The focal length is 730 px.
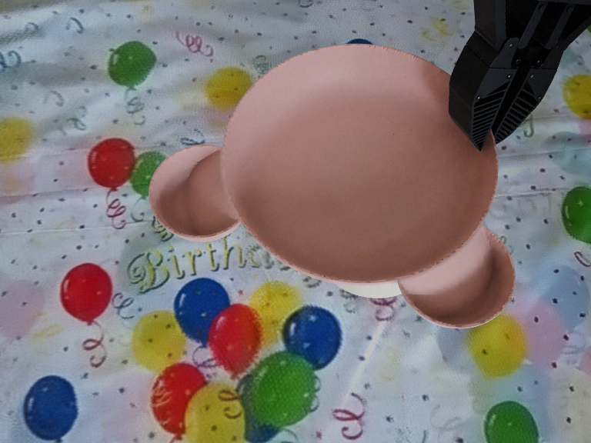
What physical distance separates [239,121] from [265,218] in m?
0.07

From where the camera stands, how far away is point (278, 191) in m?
0.49

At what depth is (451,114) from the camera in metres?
0.47

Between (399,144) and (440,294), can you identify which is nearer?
(440,294)

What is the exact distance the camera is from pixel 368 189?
0.49 meters

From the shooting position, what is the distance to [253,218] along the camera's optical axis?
18.50 inches

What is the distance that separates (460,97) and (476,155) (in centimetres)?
4.9

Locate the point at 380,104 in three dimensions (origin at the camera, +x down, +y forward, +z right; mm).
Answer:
(-83, 516, 60)

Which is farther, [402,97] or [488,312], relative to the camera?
[402,97]

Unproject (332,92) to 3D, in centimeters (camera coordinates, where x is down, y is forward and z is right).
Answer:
(-9.1, 51.8, 2.6)

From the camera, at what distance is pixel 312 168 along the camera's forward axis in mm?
495

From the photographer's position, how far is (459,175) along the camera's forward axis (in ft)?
1.60

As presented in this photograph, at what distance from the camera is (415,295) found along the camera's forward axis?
1.408 ft

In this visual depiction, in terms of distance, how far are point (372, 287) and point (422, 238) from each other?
5.3 cm

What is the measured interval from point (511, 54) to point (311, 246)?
0.551 feet

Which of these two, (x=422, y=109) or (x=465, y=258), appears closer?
(x=465, y=258)

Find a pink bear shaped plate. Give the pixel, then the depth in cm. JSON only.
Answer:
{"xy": [386, 191], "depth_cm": 48.7}

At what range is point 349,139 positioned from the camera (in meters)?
0.50
